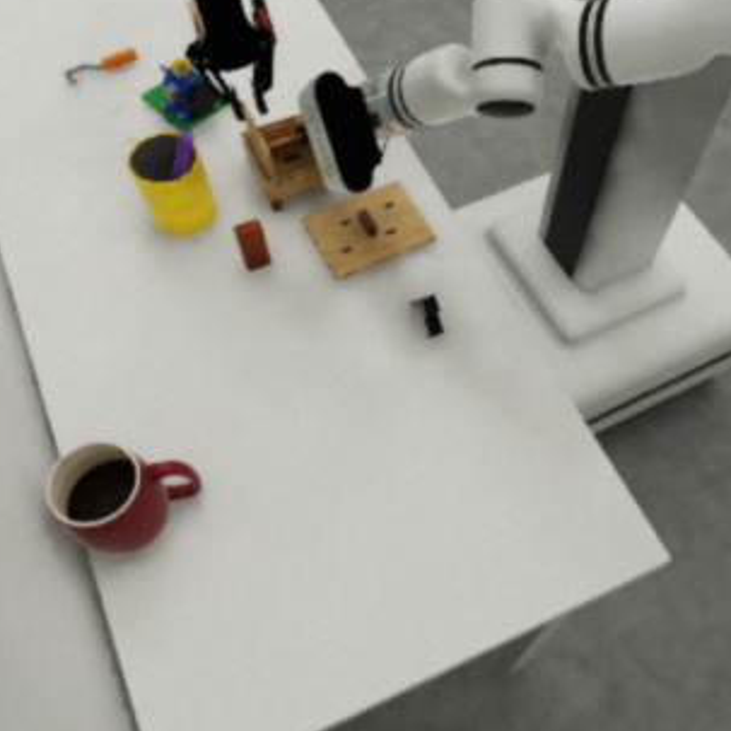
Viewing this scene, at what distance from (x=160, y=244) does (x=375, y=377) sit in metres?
0.304

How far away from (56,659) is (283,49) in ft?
2.683

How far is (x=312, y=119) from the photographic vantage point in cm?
66.6

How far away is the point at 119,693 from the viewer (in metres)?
0.634

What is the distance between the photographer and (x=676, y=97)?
96.4cm

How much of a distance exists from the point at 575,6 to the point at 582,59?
0.039m

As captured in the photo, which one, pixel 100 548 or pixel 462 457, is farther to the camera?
pixel 462 457

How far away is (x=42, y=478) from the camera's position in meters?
0.696

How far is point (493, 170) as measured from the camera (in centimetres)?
193.9

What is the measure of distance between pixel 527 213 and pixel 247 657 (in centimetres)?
103.3

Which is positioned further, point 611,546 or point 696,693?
point 696,693

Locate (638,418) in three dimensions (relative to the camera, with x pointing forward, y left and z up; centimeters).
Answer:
(150.7, -58.2, -11.5)

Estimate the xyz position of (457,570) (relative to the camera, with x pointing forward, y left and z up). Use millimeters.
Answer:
(654, -86, -191)

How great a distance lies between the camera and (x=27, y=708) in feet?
1.523

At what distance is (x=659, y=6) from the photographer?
0.492m

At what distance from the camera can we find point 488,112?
23.42 inches

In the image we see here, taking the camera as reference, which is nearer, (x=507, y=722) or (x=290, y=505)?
(x=290, y=505)

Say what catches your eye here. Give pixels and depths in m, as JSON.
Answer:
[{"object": "pot", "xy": [155, 165], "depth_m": 0.876}, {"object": "lid", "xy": [394, 225], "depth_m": 0.859}, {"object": "motor", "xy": [194, 88], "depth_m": 0.934}, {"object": "red cup", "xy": [119, 515], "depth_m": 0.616}]
